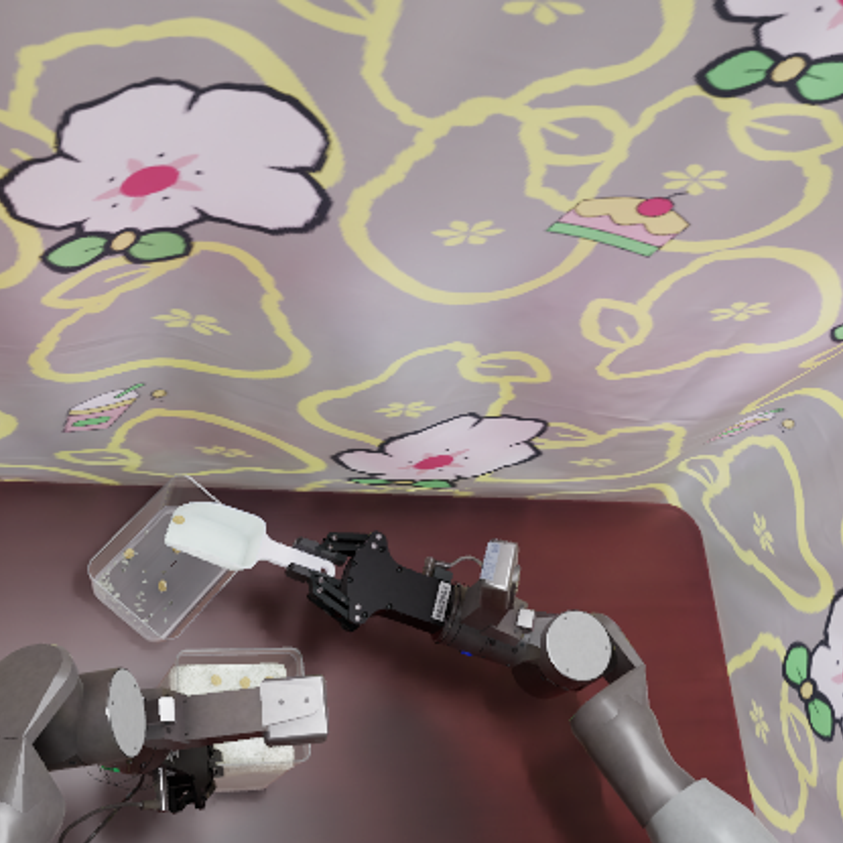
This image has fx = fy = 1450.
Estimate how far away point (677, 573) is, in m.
1.587
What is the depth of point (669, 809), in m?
1.244
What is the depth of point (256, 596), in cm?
139.6
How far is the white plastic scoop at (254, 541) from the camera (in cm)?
130.8
